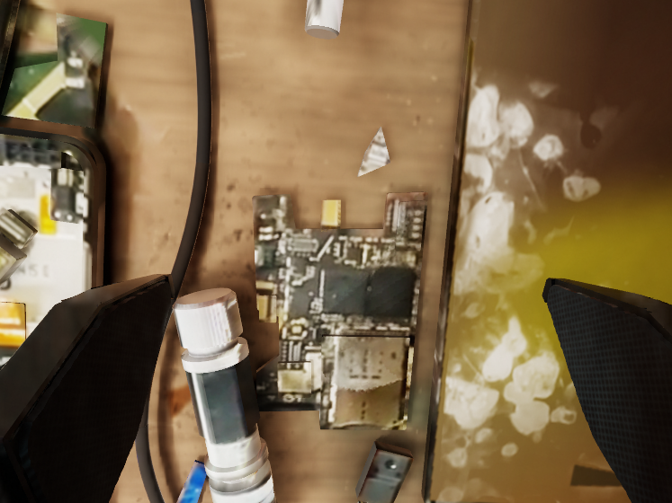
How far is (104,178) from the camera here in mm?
124

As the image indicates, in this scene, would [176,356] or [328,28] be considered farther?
[176,356]

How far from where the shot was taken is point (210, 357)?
12.0 centimetres

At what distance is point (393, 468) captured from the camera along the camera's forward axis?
14.2 cm

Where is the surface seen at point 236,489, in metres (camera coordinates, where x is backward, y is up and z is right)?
(-0.126, -0.062, -0.026)

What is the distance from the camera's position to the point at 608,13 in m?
0.126

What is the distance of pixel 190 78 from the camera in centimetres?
12.3

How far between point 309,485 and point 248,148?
10.0 cm

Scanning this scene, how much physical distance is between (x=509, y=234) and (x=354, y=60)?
0.063 m

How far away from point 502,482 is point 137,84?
0.502 ft

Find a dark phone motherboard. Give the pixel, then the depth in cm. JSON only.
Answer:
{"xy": [348, 323], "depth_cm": 13.6}

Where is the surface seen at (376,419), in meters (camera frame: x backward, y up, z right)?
(-0.140, -0.048, 0.012)

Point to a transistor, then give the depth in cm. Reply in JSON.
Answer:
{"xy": [383, 480], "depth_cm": 14.2}

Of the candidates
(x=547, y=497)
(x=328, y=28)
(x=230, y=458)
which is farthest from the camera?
(x=547, y=497)

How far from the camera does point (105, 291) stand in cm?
8.4

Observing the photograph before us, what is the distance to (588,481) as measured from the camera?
5.92 inches

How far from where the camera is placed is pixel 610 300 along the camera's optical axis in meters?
0.086

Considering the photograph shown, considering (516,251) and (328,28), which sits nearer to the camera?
(328,28)

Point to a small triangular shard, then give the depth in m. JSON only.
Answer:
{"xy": [376, 149], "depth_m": 0.128}

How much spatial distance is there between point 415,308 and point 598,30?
88mm
